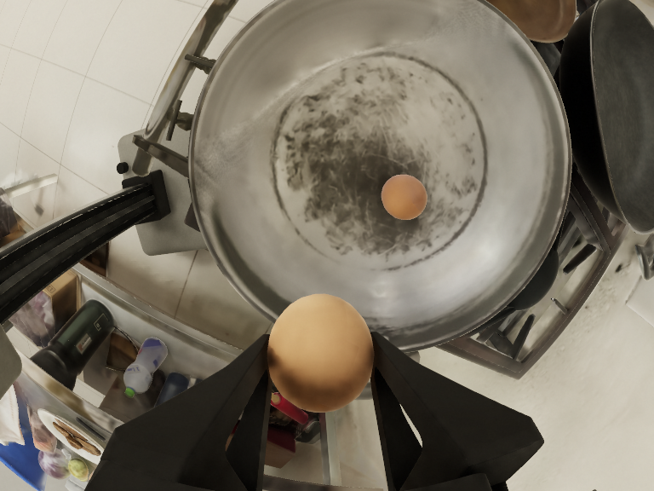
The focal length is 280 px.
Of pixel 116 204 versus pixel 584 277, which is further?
pixel 116 204

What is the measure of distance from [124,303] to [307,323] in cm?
98.0

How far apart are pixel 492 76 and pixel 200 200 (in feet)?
0.948

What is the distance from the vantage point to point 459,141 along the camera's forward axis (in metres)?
0.262

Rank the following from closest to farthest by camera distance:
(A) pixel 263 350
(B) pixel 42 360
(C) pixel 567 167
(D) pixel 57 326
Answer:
(A) pixel 263 350
(C) pixel 567 167
(B) pixel 42 360
(D) pixel 57 326

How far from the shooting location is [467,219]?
29.6 cm

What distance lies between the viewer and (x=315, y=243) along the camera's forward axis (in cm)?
29.8

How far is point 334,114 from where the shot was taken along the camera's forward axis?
0.249 m

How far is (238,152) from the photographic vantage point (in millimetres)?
231

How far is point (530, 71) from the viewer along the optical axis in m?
0.169

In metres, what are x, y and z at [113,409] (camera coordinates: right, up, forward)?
(-0.764, -0.587, 0.684)

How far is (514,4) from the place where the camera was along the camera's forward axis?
0.194m

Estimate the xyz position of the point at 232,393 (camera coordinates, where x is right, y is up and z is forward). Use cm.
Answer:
(-2.3, -3.6, 5.9)

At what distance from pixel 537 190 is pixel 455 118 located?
116 mm

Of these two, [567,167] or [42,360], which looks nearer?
[567,167]

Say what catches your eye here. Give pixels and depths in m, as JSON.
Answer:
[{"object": "brown egg", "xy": [333, 361], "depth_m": 0.084}, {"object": "dark green cylinder", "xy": [73, 339], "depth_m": 0.583}, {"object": "white bottle", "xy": [141, 369], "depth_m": 0.680}]

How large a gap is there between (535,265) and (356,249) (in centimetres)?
19.2

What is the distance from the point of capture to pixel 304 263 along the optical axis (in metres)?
0.297
